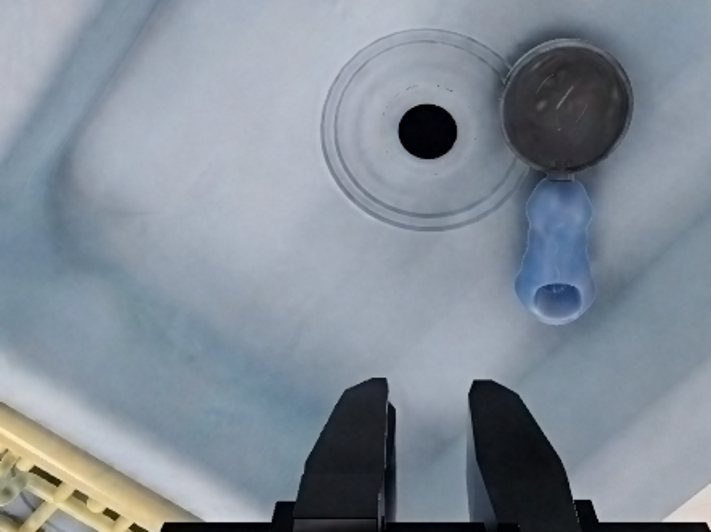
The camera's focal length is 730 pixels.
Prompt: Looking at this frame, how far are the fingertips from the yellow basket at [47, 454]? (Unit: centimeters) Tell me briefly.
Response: Around 10.1 centimetres, I'd say.

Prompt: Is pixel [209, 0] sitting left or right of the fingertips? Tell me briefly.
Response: Left, judging by the image.

